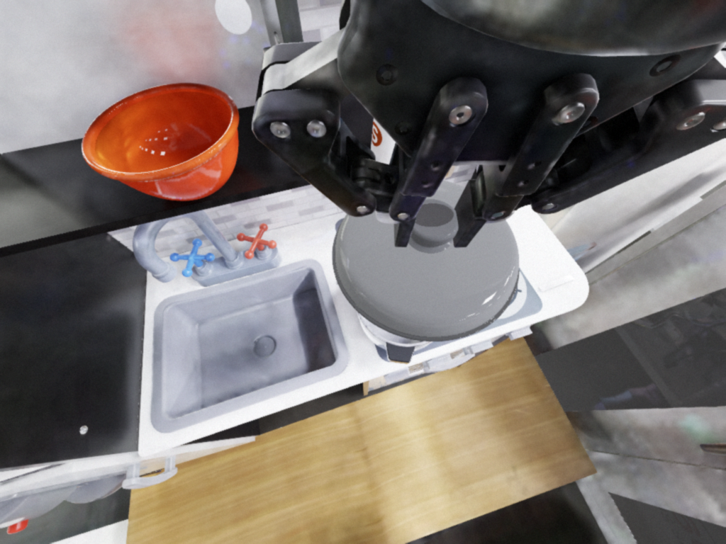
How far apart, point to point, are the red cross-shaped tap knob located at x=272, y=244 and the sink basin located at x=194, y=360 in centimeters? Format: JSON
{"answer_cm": 23.0}
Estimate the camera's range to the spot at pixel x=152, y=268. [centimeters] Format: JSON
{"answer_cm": 30.0}
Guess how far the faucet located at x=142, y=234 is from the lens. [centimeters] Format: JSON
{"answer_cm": 27.7}
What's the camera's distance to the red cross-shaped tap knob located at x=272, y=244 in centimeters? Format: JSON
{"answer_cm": 39.6}
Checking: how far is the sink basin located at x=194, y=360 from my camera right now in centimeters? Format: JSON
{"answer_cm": 44.0}
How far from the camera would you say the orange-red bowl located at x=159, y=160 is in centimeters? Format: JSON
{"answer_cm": 25.1}
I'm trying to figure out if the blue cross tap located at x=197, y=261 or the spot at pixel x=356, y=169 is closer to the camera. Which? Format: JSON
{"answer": "spot at pixel x=356, y=169"}
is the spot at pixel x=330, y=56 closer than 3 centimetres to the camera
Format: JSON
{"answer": false}
